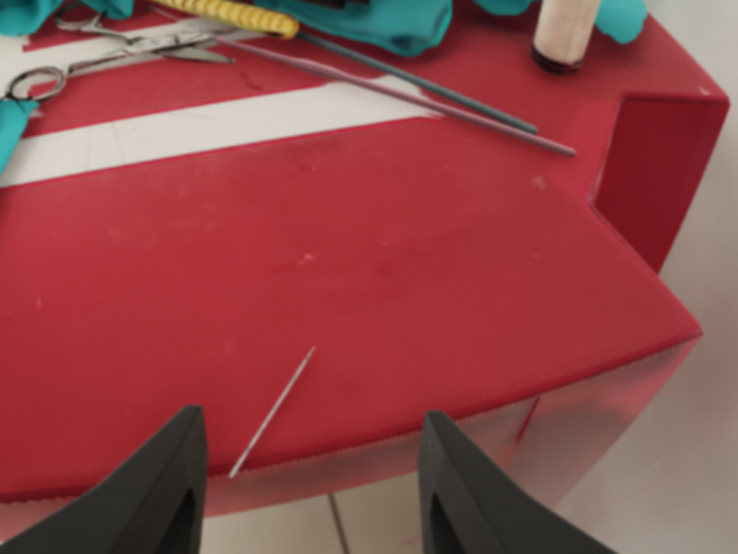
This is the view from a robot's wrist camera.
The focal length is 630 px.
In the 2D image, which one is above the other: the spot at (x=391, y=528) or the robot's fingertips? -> the robot's fingertips
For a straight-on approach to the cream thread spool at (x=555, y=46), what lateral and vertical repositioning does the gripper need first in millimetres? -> 83 right and 48 up
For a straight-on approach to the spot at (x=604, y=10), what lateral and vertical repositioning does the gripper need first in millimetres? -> 111 right and 60 up
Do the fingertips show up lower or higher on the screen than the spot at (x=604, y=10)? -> lower
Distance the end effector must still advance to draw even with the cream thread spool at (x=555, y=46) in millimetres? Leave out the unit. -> 129
